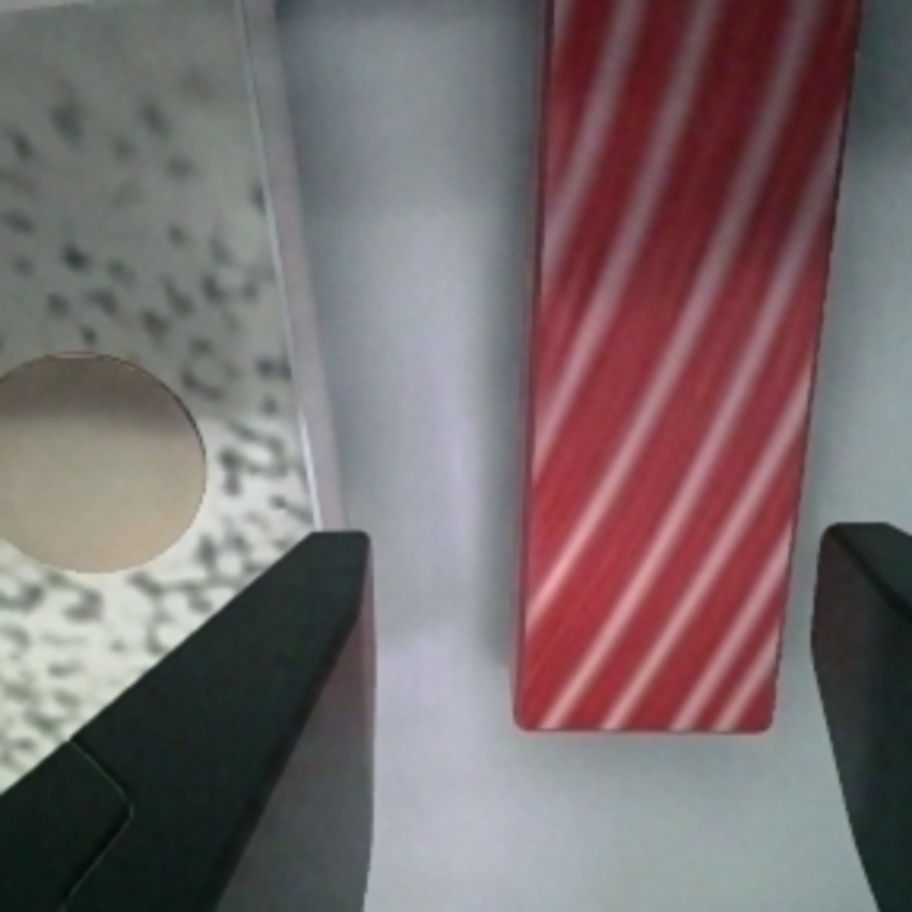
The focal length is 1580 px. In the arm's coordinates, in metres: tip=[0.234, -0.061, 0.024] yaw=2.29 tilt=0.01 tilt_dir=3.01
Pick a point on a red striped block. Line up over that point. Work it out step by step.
Red striped block: at (679, 144)
Where the gripper would land: (550, 408)
Error right in the image ≈ 0.010 m
Error up in the image ≈ 0.023 m
Image right, in the arm's axes = (cos(yaw), sin(yaw)) = (cos(2.29), sin(2.29)) = (-0.659, 0.752)
Image up, in the arm's axes = (-sin(yaw), cos(yaw)) = (-0.752, -0.659)
Move = error right × image right + error up × image up = 0.010 × (-0.659, 0.752) + 0.023 × (-0.752, -0.659) = (-0.024, -0.008) m
Target = tip + move = (0.234, -0.061) + (-0.024, -0.008) = (0.210, -0.069) m
Length of the move = √((-0.024)² + (-0.008)²) = 0.025 m
Lined up already (within 0.02 m)? 0.025 ≥ 0.02, so no
